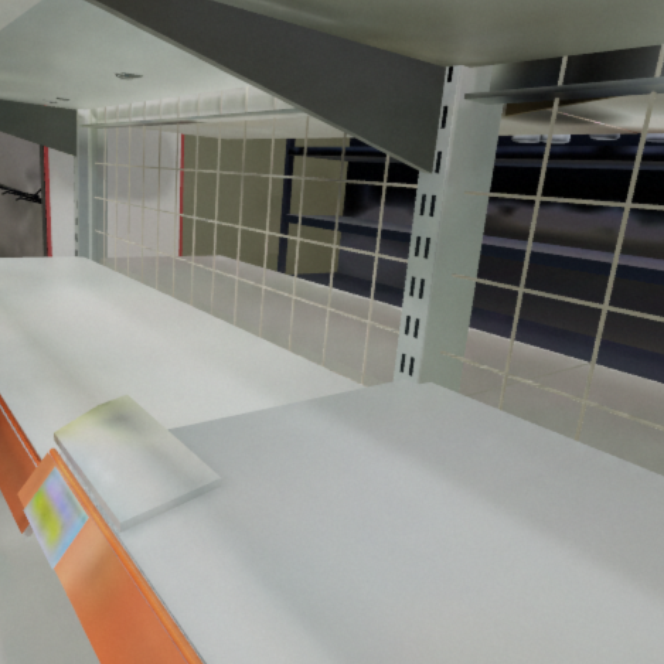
Judging from the image, how far is pixel (449, 0) from the white rectangular slab seen at (139, 462)?
A: 0.153 m
B: 0.282 m
Answer: B
Work out how far the white rectangular slab seen at (139, 462) is from the camera's viewpoint.
A: 0.163 m
B: 0.300 m
Answer: B
Camera distance of pixel (256, 23)?
A: 0.325 m
B: 0.160 m
Answer: A
How far off is pixel (419, 99) from whoever took this picture?
A: 1.043 m
B: 0.426 m
C: 0.666 m
D: 1.632 m
Answer: B
How do pixel (449, 0) and pixel (388, 65) compare, which is closer to the camera?
A: pixel (388, 65)
B: pixel (449, 0)
Answer: B
How far is pixel (395, 153) from where the picture was taken?
A: 1.352 m
B: 0.757 m
C: 0.423 m
Answer: C
